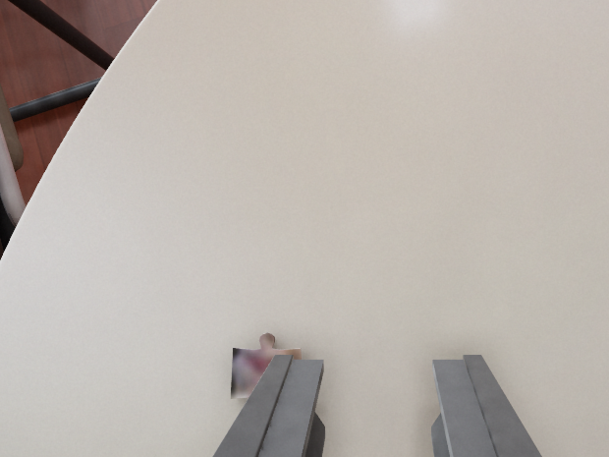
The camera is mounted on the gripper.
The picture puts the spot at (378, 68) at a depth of 0.153 m.
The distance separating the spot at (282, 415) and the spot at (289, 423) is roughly 0.003 m.
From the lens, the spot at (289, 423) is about 0.098 m away.
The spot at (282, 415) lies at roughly 0.100 m from the camera.
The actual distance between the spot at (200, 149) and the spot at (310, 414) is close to 0.093 m.
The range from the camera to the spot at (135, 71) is 0.166 m.
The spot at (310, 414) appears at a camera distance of 0.100 m.
